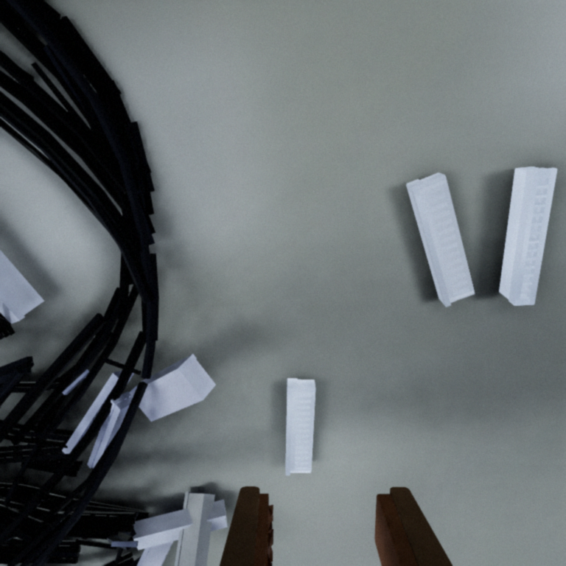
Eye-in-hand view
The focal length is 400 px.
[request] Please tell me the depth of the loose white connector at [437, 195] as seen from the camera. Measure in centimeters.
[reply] 8.8 centimeters, roughly.
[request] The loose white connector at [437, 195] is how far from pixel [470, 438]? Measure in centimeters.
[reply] roughly 7.6 centimeters
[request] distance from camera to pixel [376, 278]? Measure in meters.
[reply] Roughly 0.100 meters from the viewpoint.
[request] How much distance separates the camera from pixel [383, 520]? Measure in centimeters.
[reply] Roughly 8.3 centimeters.
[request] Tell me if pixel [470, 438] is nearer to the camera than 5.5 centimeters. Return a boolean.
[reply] False
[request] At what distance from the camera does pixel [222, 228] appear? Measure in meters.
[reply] Roughly 0.095 meters.
